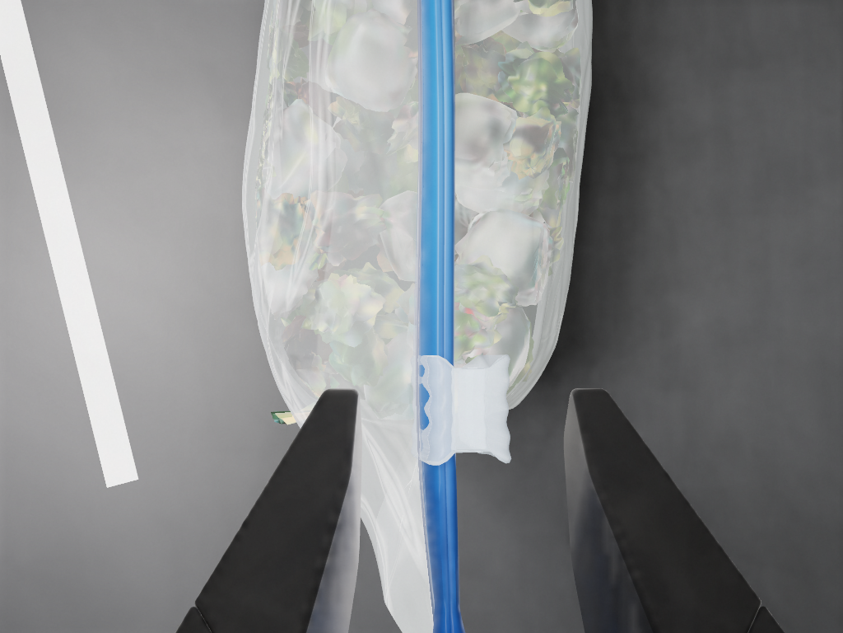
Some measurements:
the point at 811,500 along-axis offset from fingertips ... 7.8 cm.
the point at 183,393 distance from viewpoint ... 26.8 cm.
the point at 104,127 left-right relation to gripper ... Left.
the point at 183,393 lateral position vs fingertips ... Left: 6.9 cm.
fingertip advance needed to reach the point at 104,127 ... 15.1 cm.
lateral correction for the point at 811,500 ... Right: 9.8 cm.
